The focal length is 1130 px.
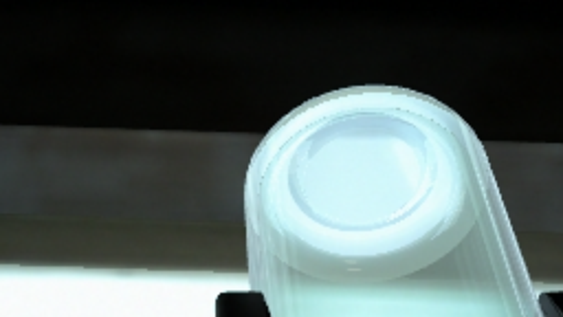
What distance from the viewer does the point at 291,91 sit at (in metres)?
0.37

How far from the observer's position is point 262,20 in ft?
1.33

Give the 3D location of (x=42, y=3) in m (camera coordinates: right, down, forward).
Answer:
(-0.087, -0.056, 0.405)

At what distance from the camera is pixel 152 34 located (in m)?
0.39

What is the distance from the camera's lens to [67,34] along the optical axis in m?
0.39

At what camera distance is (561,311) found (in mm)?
160

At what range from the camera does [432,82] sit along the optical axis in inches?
14.96

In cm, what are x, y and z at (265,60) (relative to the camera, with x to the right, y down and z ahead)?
(-0.6, -3.3, 38.3)

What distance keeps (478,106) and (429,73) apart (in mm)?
23

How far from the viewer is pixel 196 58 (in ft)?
1.25

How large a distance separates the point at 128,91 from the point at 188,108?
0.02 metres

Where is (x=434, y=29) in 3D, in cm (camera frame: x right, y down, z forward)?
(5.4, -4.6, 41.1)

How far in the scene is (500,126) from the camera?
361 mm

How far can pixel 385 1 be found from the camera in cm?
42.7
